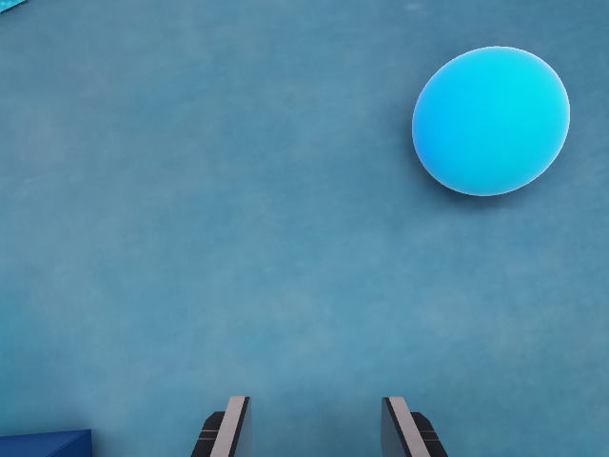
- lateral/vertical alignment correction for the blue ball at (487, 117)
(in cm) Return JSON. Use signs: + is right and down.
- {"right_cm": 6.3, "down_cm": -10.8}
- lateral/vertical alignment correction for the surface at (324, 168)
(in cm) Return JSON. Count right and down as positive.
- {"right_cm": 0.6, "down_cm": -8.9}
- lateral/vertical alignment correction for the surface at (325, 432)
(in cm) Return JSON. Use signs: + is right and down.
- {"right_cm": 0.6, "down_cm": 3.4}
